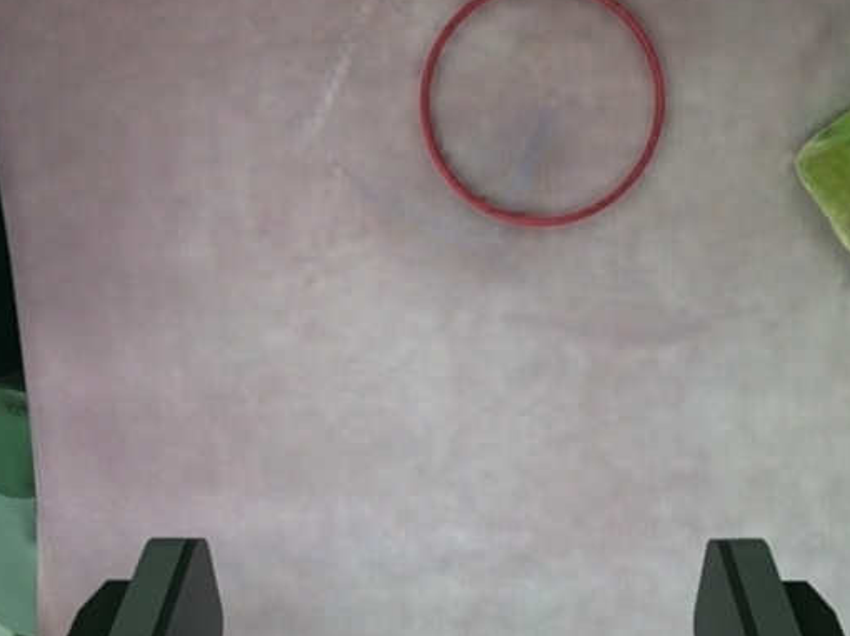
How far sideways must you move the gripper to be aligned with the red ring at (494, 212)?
Right by 1.3 centimetres
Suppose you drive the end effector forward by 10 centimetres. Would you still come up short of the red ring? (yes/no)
Yes
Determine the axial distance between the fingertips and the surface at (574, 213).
31.4 centimetres
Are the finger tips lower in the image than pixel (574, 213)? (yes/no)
Yes
